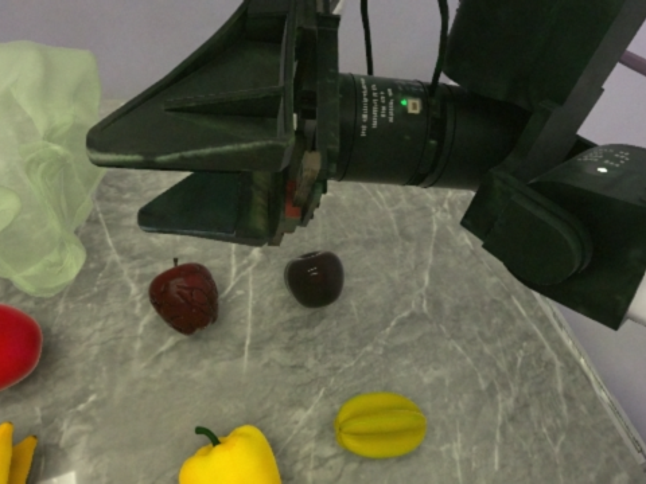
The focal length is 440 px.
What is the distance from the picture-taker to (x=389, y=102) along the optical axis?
0.723 ft

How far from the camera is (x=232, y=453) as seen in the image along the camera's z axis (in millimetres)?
327

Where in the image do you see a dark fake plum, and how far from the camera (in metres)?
(315, 273), 0.454 metres

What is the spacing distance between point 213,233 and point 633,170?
21.0 centimetres

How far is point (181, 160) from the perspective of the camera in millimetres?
165

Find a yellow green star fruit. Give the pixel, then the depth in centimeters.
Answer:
(381, 416), 40.6 centimeters

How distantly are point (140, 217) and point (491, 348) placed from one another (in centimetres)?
46.0

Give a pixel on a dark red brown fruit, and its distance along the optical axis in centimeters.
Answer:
[193, 291], 40.6 centimeters

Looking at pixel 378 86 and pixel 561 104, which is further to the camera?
pixel 378 86

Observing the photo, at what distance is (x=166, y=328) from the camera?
43.8 centimetres

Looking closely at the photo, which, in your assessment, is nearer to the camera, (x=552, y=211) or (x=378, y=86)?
(x=552, y=211)

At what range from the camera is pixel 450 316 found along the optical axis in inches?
22.13

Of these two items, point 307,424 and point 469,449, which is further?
point 469,449

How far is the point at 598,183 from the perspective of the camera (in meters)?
0.189

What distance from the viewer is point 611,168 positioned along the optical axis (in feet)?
0.663

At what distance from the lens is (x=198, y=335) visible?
445 millimetres

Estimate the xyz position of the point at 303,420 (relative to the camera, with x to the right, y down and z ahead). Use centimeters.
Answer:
(-2.0, 17.5, 43.4)

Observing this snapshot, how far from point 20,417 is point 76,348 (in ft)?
0.224

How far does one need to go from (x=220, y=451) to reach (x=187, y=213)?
0.616 feet

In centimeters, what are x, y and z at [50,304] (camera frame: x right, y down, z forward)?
(-26.5, 6.1, 41.4)
